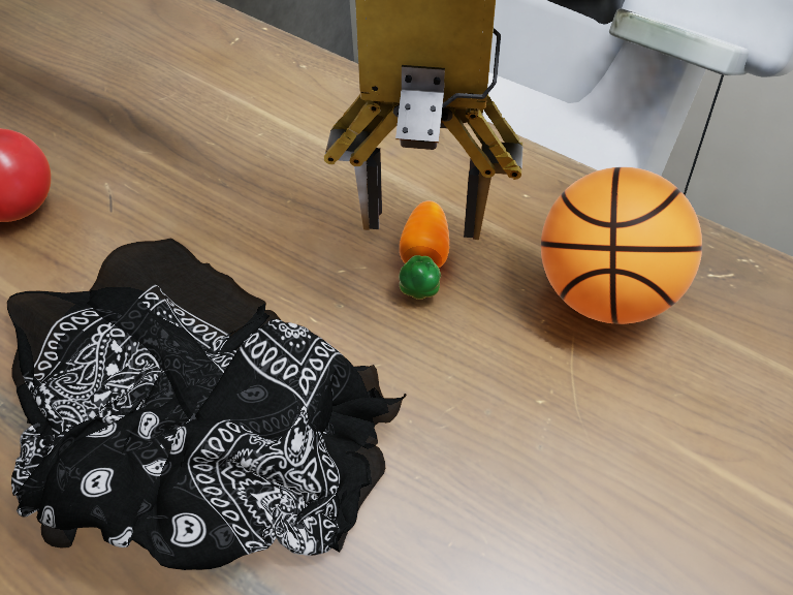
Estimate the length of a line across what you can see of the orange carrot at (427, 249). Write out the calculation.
Physical span ≈ 3.9 cm
Edge pixels: (399, 249), (449, 250)
Span in the image = √((449 - 399)² + (250 - 249)²) = 50 px
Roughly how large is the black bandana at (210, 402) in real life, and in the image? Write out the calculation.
Physical span ≈ 26.7 cm
Edge pixels: (21, 407), (402, 398)
Span in the image = √((402 - 21)² + (407 - 398)²) = 381 px
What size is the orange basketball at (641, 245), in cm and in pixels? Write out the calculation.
Physical span ≈ 11.3 cm
Edge pixels: (541, 245), (701, 245)
Span in the image = 701 - 541 = 160 px
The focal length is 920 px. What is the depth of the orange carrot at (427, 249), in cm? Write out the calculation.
Depth = focal length · physical span / span in the image = 920 · 3.9 / 50 = 71.8 cm
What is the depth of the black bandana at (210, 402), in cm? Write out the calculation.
Depth = focal length · physical span / span in the image = 920 · 26.7 / 381 = 64.5 cm
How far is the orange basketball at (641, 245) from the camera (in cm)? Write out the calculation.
Depth = focal length · physical span / span in the image = 920 · 11.3 / 160 = 65.0 cm
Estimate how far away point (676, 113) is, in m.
1.128
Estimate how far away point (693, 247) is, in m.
0.645
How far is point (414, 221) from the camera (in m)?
0.733
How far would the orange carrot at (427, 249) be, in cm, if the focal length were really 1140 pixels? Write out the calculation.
Depth = focal length · physical span / span in the image = 1140 · 3.9 / 50 = 88.9 cm
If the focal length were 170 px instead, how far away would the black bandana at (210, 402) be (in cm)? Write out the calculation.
Depth = focal length · physical span / span in the image = 170 · 26.7 / 381 = 11.9 cm
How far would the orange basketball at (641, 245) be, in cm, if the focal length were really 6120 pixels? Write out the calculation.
Depth = focal length · physical span / span in the image = 6120 · 11.3 / 160 = 432.2 cm
